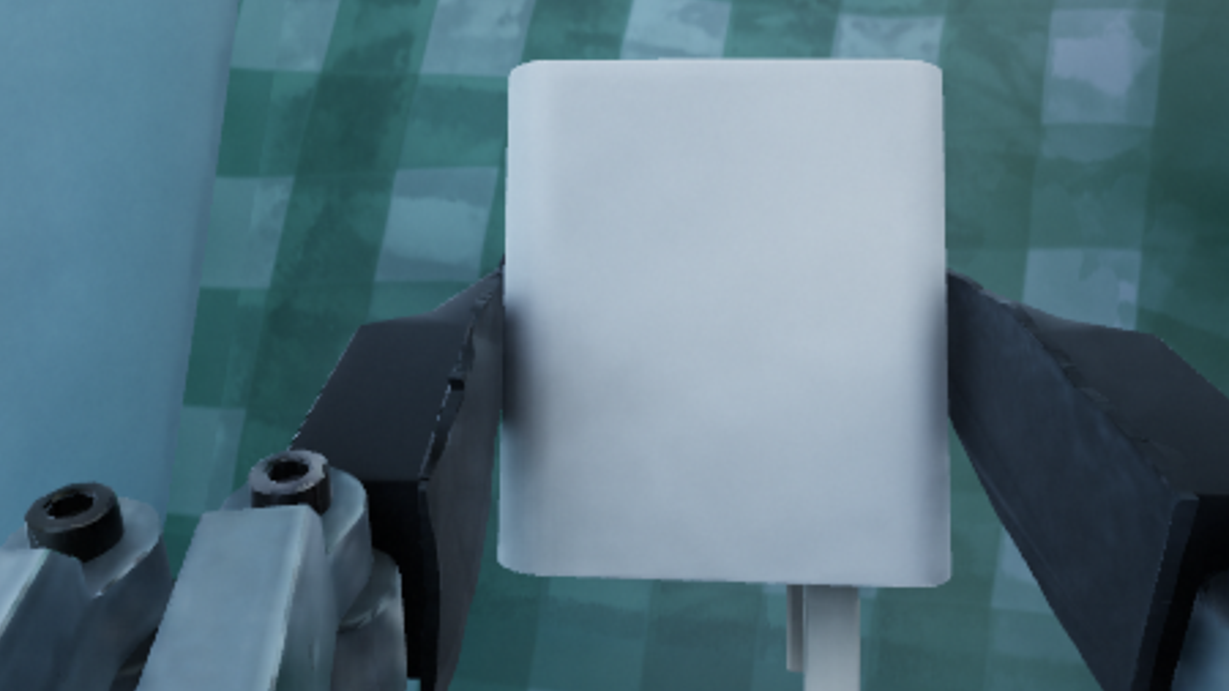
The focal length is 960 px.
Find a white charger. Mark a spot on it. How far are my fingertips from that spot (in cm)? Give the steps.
Where the fingertips would meet: pixel (711, 278), depth ~ 13.0 cm
White charger: pixel (684, 241), depth ~ 10.9 cm
Forward = object depth - fingertip depth = 10.9 - 13.0 = -2.1 cm
Right of the fingertips ~ -0.6 cm
Down from the fingertips ~ -0.5 cm
Distance = sqrt(forward**2 + right**2 + down**2) = sqrt((-2.1)**2 + (-0.6)**2 + (-0.5)**2) = 2.2 cm
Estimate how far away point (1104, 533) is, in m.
0.075
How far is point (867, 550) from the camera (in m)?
0.105
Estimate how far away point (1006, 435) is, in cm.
9.5
